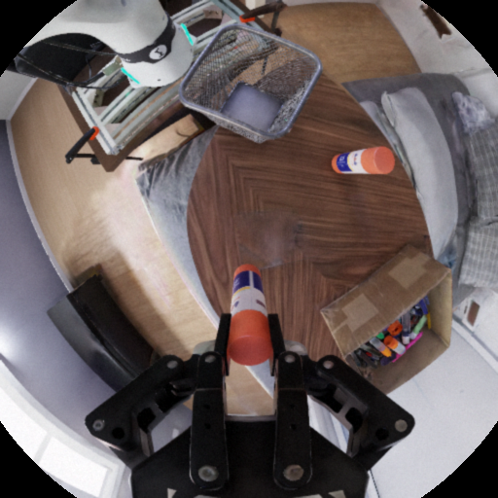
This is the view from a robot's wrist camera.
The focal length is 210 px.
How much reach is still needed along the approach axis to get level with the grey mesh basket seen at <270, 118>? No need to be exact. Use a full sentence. Only counting the approach direction, the grey mesh basket seen at <270, 118> is forward of the fingertip plane by 0.16 m.
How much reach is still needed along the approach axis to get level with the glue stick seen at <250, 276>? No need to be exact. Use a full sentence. Only counting the approach direction, the glue stick seen at <250, 276> is forward of the fingertip plane by 0.05 m.
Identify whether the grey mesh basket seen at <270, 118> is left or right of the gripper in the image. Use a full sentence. The lateral correction needed for the grey mesh basket seen at <270, 118> is to the right.
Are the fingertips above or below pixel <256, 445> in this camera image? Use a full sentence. The fingertips appear above pixel <256, 445> in the camera image.
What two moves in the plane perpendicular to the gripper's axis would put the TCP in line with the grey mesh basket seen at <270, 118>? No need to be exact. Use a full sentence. To center the grey mesh basket seen at <270, 118> on the tool axis, the gripper moves 0.03 m right and 0.18 m up.
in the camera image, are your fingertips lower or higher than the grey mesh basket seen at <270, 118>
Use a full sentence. The fingertips are lower in the camera image.
